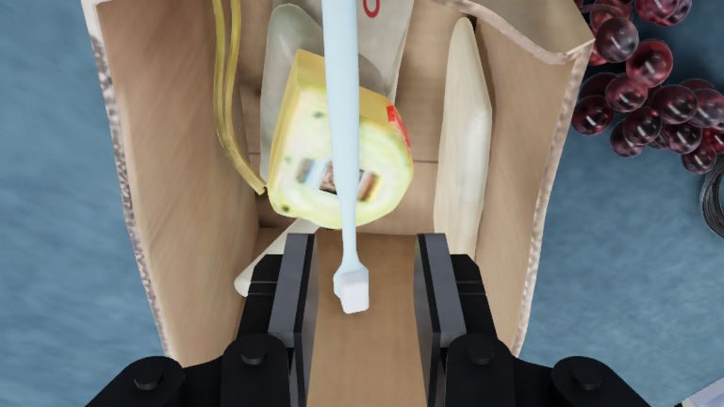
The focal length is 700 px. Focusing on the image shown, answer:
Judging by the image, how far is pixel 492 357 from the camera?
5.10 inches

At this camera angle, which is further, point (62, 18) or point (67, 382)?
point (67, 382)

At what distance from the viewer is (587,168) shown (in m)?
0.417

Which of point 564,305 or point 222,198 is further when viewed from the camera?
point 564,305

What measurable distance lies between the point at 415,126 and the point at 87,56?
0.590 feet

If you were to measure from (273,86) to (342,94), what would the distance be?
0.059 m

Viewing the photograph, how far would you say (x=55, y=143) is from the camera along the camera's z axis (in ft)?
1.338

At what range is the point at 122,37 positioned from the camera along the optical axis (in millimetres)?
205

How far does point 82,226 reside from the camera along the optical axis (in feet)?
1.482

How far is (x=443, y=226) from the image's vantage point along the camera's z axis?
0.364 m

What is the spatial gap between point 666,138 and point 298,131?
0.630 feet

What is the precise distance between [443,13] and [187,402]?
26.6 centimetres

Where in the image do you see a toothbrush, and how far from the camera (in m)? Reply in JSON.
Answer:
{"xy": [343, 162], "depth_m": 0.314}

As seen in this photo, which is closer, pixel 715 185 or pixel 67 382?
pixel 715 185

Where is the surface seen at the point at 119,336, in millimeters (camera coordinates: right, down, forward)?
(-183, 100, 526)

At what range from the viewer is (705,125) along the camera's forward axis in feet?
1.136

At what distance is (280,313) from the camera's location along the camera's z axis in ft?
0.464

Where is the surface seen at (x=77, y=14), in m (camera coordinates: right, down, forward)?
(-0.144, -0.095, 0.353)
